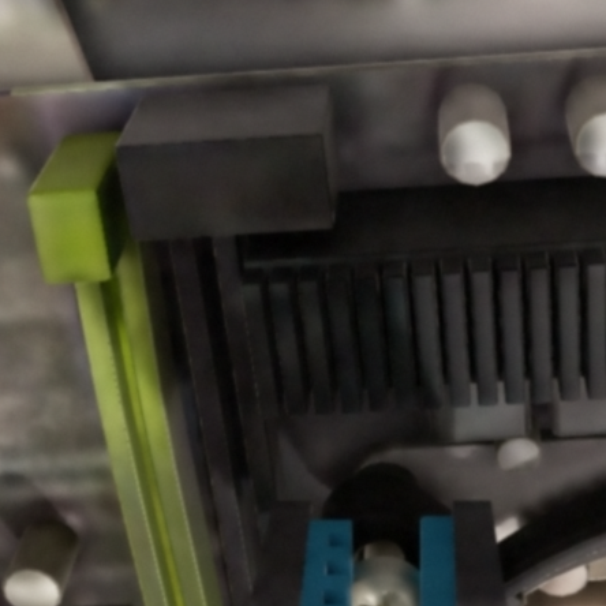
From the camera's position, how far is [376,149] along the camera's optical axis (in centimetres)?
13.2

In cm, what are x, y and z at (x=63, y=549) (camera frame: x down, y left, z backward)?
(2.6, 2.6, -15.2)

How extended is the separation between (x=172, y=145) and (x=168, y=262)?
0.071 ft

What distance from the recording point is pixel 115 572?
0.158 metres

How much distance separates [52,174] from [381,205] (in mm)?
29

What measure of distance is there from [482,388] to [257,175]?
27 mm

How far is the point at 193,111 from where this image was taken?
12.6 centimetres

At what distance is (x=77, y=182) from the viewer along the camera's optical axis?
0.122 metres

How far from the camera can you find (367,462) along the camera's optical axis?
146mm

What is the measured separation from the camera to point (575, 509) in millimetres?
139

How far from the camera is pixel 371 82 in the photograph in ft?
0.424

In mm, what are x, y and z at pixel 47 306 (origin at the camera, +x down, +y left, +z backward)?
(0, 25, -143)

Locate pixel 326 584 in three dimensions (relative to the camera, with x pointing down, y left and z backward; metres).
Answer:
(0.024, -0.002, -0.120)

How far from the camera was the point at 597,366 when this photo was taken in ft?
0.397

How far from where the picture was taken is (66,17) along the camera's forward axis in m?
0.133
